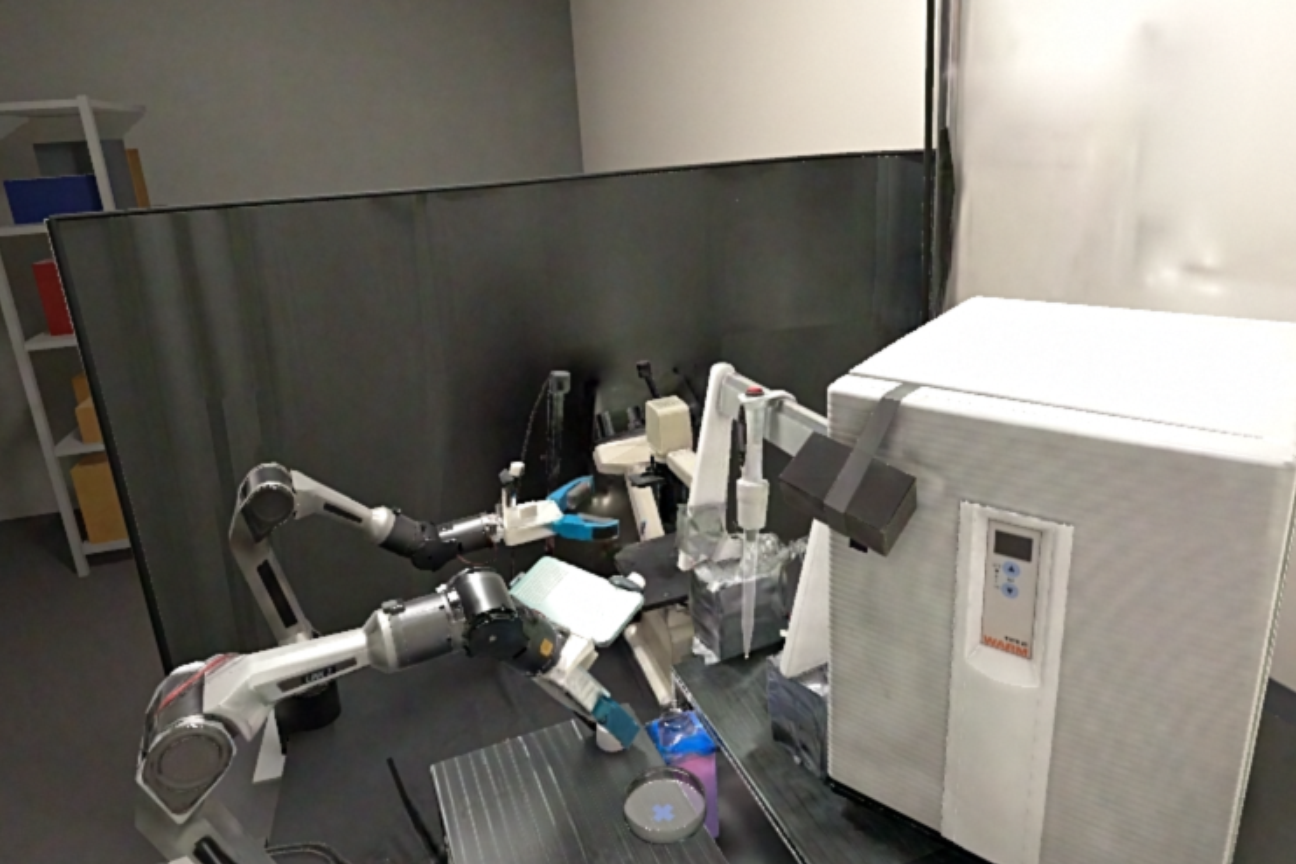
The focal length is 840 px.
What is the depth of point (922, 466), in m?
0.706
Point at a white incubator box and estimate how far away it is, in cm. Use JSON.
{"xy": [1139, 509], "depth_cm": 60.8}
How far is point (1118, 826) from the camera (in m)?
0.685
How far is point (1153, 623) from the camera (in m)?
0.624
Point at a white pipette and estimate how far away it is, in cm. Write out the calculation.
Pixel: (749, 487)
Opposite edges: (738, 510), (769, 391)
Apparent size = √((769 − 738)² + (510 − 391)²) = 123 px
Actual size ≈ 14.8 cm
Distance from the camera = focal length × actual size / apparent size = 840 × 14.8 / 123 = 101.1 cm
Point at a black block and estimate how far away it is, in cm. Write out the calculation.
Pixel: (873, 497)
Opposite edges: (862, 543), (901, 470)
Apparent size = √((901 − 862)² + (543 − 470)²) = 83 px
Actual size ≈ 7.2 cm
Distance from the camera = focal length × actual size / apparent size = 840 × 7.2 / 83 = 72.9 cm
